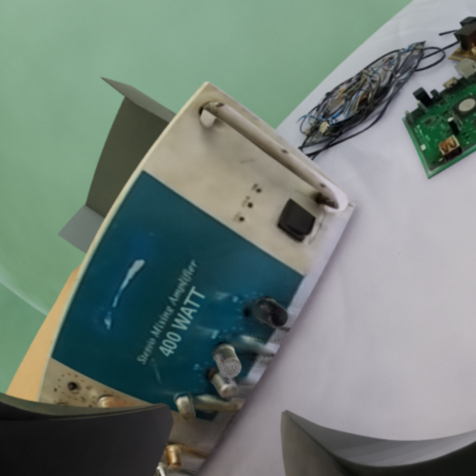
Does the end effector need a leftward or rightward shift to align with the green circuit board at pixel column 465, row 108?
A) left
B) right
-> B
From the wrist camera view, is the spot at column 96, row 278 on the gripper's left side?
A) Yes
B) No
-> A
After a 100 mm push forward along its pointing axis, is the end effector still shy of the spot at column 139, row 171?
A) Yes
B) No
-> B
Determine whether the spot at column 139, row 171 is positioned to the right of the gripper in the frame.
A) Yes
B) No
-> B
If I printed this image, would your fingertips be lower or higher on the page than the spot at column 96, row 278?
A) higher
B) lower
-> B
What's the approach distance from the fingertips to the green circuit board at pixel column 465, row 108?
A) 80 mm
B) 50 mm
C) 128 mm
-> A
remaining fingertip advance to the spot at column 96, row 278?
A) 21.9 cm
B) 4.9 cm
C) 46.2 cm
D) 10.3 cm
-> B
